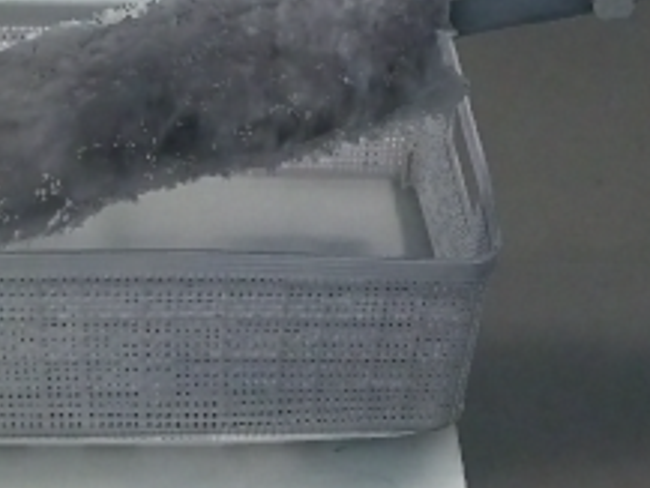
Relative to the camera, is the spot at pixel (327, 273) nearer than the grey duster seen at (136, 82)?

No

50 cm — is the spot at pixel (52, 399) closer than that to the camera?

No

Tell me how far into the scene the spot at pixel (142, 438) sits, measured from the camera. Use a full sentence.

In camera coordinates, the spot at pixel (142, 438) has a depth of 108.1 cm.

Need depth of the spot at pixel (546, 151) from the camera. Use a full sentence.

The distance between the lens and the spot at pixel (546, 151) is 278.6 cm.

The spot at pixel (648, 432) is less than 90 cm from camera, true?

No

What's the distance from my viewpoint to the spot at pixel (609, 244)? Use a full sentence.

The estimated depth of the spot at pixel (609, 244) from the camera is 259.9 cm.

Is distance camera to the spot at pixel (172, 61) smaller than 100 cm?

Yes

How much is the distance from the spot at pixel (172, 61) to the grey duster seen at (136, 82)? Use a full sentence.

The distance of the spot at pixel (172, 61) from the grey duster seen at (136, 82) is about 1.9 cm.

